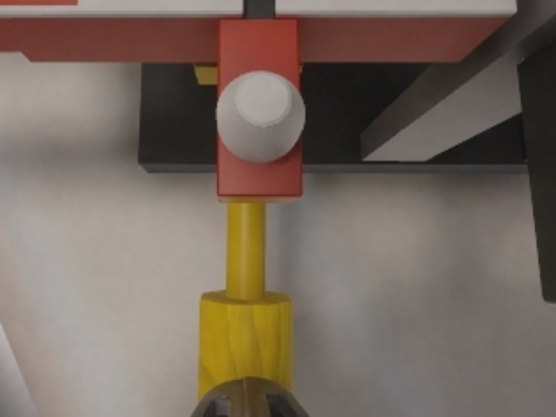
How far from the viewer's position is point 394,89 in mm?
148

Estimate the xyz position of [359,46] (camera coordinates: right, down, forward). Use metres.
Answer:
(0.011, -0.023, 0.070)

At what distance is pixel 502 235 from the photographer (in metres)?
0.165

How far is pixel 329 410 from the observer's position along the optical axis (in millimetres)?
156

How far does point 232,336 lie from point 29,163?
0.333 ft

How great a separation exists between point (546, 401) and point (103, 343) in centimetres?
13.1

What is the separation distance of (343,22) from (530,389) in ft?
0.457

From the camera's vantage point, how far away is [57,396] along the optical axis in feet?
0.518

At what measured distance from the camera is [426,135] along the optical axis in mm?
116

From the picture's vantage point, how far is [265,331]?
95 mm

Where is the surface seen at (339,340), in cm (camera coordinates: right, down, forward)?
(1.7, 3.8, 15.8)

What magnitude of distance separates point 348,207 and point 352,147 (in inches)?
0.91

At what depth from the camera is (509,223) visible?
0.165 m

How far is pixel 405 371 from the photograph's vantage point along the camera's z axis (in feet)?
0.521

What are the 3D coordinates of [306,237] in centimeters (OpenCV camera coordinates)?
(0.8, 0.8, 15.9)

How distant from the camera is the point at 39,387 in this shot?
16.1 centimetres
